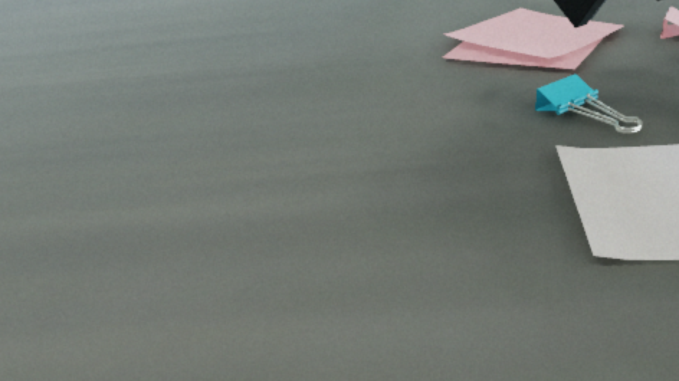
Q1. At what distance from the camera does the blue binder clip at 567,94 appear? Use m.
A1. Approx. 0.273 m.

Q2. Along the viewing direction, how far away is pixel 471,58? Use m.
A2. Approx. 0.344 m.

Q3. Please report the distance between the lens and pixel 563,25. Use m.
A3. Approx. 0.371 m.

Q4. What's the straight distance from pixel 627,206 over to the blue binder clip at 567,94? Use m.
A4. Approx. 0.084 m.

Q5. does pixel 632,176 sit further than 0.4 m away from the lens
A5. No.

